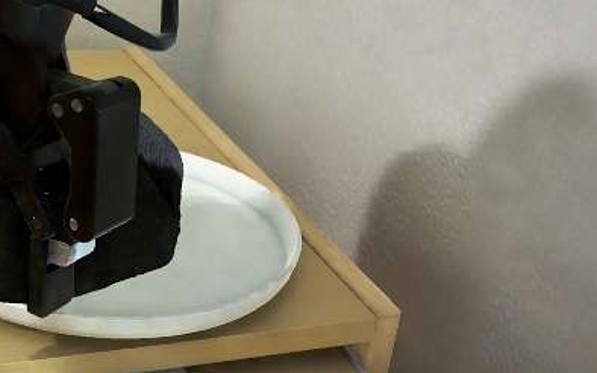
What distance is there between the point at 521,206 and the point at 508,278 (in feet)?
0.174

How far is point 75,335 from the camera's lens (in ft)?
1.918

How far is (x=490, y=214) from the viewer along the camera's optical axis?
744mm

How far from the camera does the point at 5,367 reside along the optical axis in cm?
55.1

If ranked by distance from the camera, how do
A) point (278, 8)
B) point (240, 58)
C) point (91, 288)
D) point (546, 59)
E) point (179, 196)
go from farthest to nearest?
point (240, 58) → point (278, 8) → point (546, 59) → point (179, 196) → point (91, 288)

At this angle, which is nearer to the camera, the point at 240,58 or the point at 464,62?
the point at 464,62

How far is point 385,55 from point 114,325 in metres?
0.382

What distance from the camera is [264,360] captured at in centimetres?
65.5

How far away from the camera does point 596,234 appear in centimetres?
65.3

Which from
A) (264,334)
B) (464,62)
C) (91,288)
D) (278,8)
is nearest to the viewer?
(91,288)

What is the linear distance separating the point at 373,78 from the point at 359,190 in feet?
0.327

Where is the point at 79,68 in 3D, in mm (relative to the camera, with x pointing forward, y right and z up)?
(1009, -219, 117)

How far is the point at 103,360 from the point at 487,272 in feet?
0.992

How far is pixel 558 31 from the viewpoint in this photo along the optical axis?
2.208ft

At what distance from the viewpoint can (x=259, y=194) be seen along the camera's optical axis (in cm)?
76.2

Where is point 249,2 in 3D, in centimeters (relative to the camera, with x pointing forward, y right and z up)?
(108.0, -5.2, 19.5)

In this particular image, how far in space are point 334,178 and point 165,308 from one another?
35.5 centimetres

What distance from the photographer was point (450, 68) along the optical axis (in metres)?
0.776

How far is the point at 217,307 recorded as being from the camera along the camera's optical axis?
0.596 meters

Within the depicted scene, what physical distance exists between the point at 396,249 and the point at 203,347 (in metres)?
0.285

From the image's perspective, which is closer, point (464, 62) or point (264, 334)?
point (264, 334)

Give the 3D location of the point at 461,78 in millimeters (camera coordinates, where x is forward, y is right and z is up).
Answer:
(765, 120, 80)
